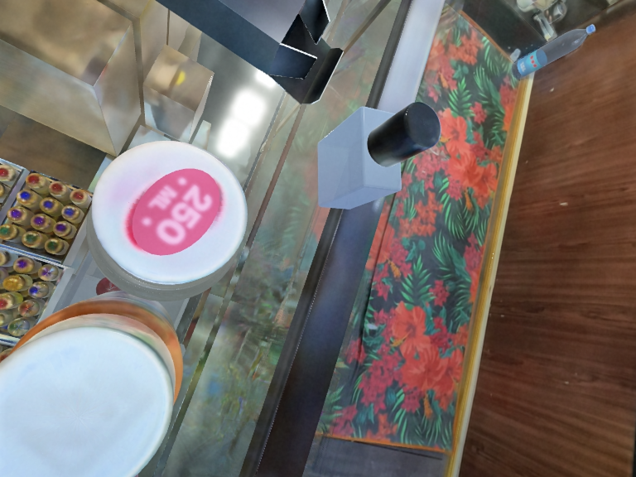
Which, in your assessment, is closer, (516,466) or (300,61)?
(300,61)

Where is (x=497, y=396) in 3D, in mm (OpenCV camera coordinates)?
(729, 641, 1395)

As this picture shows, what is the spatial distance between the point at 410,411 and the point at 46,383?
1.545m

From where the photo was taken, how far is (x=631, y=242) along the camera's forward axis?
1.199 meters

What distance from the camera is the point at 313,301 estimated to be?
24.1 centimetres

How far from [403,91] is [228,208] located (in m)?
0.249

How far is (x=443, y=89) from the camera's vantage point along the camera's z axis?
166.4 centimetres

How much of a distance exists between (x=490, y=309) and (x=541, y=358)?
306mm

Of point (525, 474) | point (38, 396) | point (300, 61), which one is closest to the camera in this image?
point (38, 396)

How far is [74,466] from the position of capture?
0.281 feet

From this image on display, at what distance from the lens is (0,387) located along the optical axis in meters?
0.081

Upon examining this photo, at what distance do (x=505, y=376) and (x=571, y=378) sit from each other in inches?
9.72

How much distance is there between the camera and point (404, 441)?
137.8cm

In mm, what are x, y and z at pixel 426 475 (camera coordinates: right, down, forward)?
(444, 975, 1410)

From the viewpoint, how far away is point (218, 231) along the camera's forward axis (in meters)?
0.097

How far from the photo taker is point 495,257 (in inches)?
64.48

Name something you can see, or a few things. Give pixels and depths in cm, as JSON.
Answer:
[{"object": "perfume bottle", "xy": [371, 180], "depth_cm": 19.5}]

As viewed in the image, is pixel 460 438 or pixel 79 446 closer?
pixel 79 446
